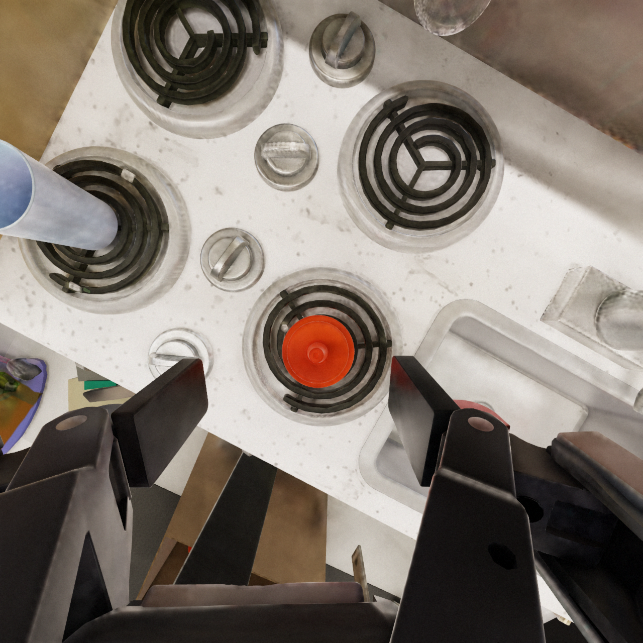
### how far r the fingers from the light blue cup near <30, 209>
0.169 m

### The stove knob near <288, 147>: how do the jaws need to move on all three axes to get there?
left: 0.016 m / up: 0.125 m / forward: 0.130 m

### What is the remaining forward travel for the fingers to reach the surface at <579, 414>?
0.163 m

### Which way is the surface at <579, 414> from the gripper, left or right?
right

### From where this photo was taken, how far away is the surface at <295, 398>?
0.216 m

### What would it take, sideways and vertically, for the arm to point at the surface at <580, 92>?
right: 0.209 m / up: 0.167 m

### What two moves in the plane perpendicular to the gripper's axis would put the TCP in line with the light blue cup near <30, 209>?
left: 0.144 m / up: 0.071 m

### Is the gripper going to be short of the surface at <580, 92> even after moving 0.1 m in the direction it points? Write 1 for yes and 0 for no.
1

